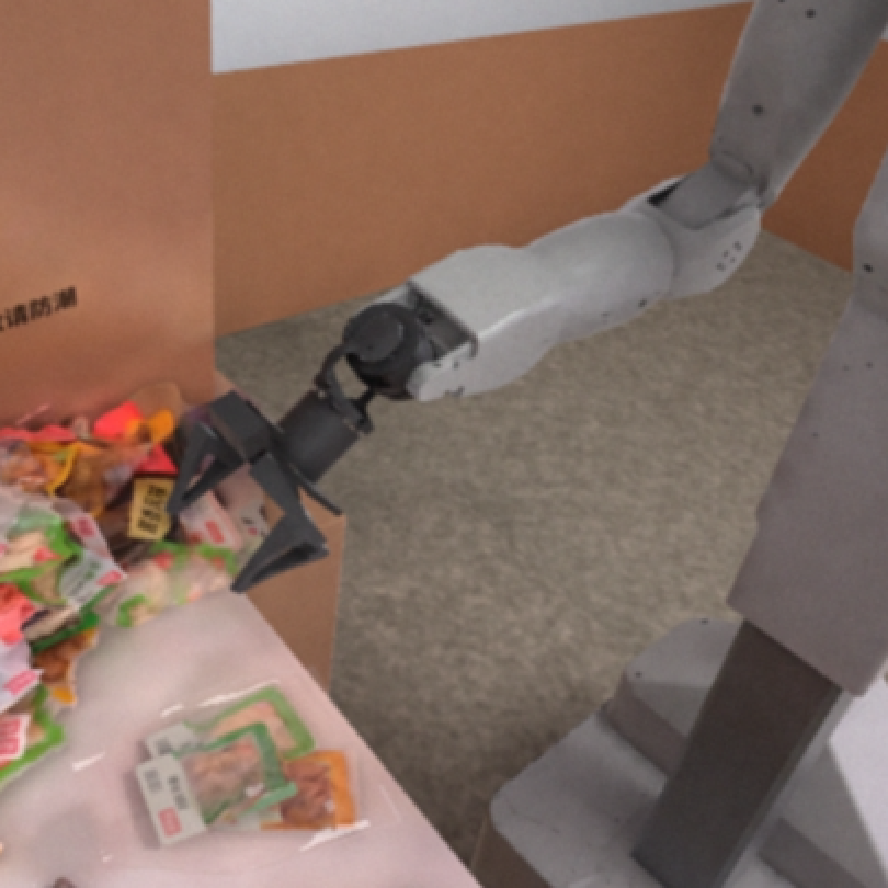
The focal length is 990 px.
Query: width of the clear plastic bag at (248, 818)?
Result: 24.6 centimetres
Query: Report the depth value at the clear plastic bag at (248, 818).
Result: 82.9 centimetres
